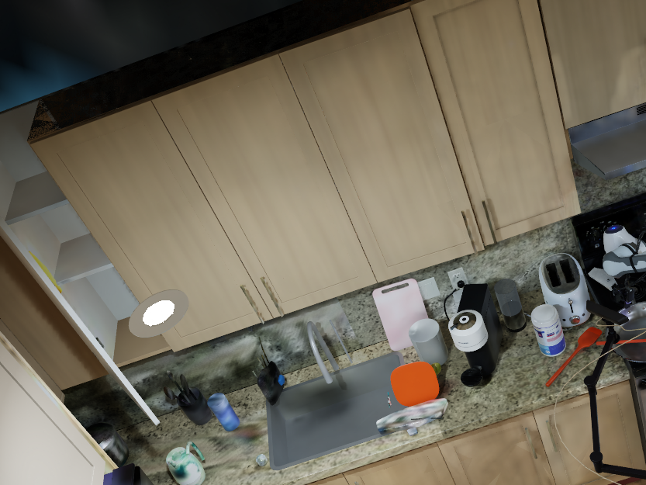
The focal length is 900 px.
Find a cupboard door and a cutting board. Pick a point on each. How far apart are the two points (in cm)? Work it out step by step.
Cupboard door: pixel (522, 163), depth ≈ 317.9 cm
Cutting board: pixel (404, 306), depth ≈ 385.9 cm
Difference in the image plane ≈ 66.5 cm
Depth difference = 385.9 − 317.9 = 68.0 cm
Total distance = √(difference in the image plane² + depth difference²) = √(66.5² + 68.0²) = 95.1 cm
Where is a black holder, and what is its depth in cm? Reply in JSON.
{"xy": [274, 388], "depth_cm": 391.2}
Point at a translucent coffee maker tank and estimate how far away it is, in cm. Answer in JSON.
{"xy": [505, 289], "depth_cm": 368.2}
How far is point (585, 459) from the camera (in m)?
3.88
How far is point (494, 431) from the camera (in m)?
3.66
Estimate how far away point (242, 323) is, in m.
3.44
